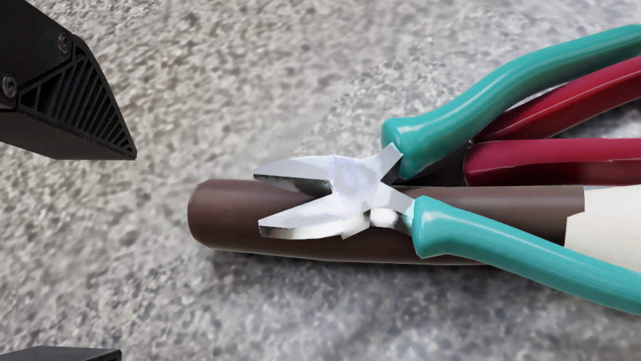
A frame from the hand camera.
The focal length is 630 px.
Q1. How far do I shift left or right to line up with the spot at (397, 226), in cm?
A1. It's 9.4 centimeters to the right.

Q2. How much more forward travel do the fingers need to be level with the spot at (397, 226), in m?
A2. 0.006 meters.

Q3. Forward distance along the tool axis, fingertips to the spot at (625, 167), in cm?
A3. About 0.9 centimeters.

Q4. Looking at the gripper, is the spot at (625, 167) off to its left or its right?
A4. I'm going with right.

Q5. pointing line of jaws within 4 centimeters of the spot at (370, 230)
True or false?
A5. False

